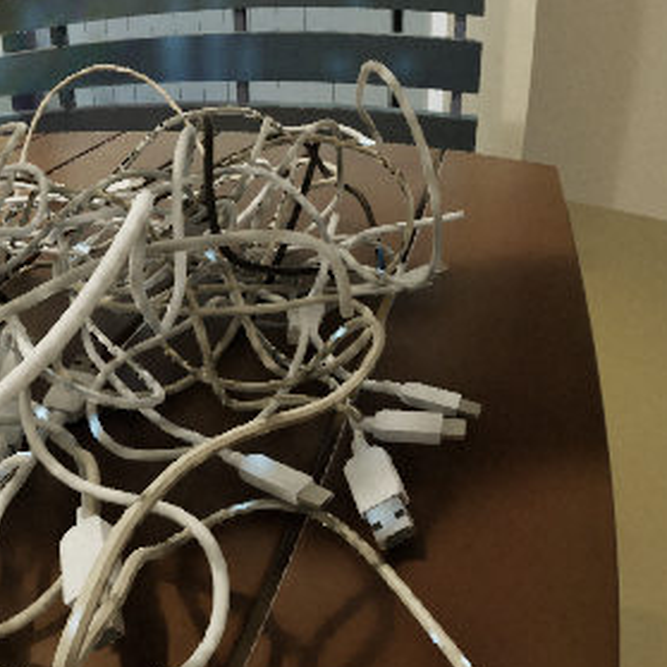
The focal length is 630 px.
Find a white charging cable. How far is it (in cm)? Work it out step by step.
Location: (364, 481)
Opposite edges: (354, 496), (398, 476)
Apparent size = √((398 − 354)² + (496 − 476)²) = 48 px
Physical size ≈ 1.2 cm
Distance = focal length × physical size ÷ apparent size = 630 × 1.2 ÷ 48 = 15.8 cm
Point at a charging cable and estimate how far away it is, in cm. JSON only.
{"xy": [419, 424], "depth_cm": 15.8}
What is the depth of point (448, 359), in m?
0.203
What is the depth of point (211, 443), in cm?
10.5
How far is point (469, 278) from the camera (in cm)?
24.8
